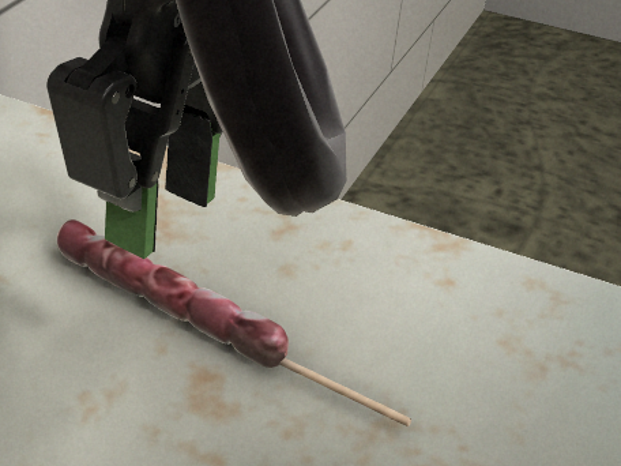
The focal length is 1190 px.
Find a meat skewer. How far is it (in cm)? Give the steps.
Location: (165, 286)
Edges: (226, 343), (243, 310)
Apparent size = √((243 - 226)² + (343 - 310)²) = 37 px
Real size ≈ 2.0 cm
Distance = focal length × real size / apparent size = 1190 × 2.0 / 37 = 64.3 cm
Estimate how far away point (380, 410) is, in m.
0.554
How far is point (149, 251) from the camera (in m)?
0.526
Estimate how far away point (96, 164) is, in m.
0.472
